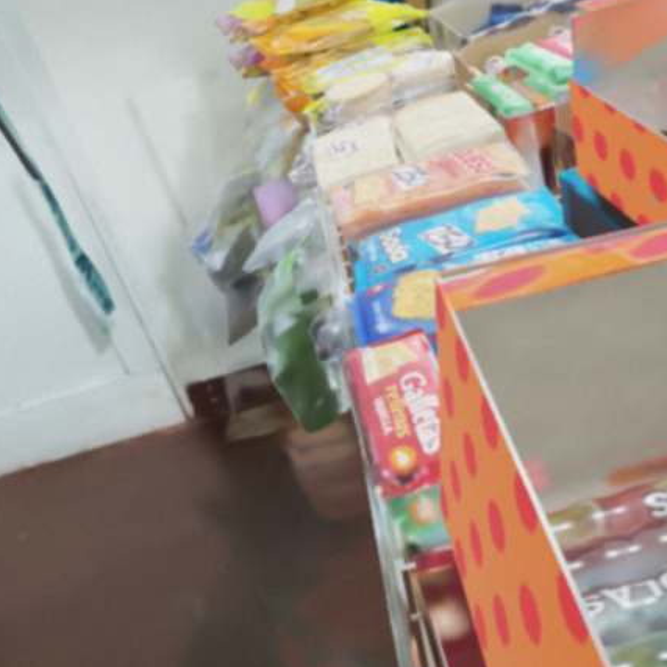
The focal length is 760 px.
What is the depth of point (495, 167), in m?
0.463
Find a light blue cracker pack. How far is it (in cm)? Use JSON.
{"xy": [391, 252], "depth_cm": 43.3}
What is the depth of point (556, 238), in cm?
40.6
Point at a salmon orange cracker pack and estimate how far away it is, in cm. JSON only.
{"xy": [435, 174], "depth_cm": 47.6}
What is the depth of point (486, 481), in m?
0.191
